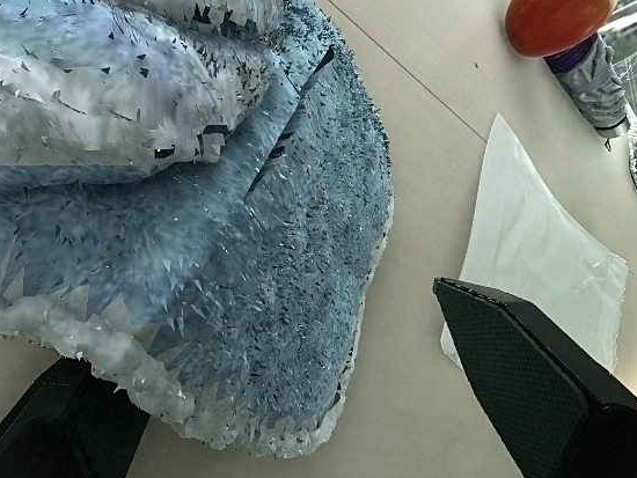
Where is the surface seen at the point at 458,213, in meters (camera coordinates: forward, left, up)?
(0.231, -0.094, 0.019)

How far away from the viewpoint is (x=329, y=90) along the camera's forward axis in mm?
100

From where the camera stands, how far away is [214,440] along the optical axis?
0.070 metres

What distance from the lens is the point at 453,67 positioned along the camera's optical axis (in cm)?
25.6

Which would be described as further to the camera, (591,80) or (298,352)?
(591,80)

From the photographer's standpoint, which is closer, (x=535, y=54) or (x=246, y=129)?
(x=246, y=129)

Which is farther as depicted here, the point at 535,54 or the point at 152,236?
the point at 535,54

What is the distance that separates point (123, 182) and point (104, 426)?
0.045 metres

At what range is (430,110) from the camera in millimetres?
227

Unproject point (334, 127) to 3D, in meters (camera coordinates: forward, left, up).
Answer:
(0.102, -0.004, 0.036)

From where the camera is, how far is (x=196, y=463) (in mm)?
107

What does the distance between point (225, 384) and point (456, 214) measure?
203 millimetres

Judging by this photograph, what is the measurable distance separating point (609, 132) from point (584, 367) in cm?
58.0

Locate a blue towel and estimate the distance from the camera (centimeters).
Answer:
[89, 189], 4.7 centimeters

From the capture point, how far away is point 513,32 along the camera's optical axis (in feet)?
1.050

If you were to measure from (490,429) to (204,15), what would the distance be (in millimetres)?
262

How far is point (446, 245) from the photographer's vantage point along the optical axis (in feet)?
0.712

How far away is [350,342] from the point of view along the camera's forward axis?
0.124 metres
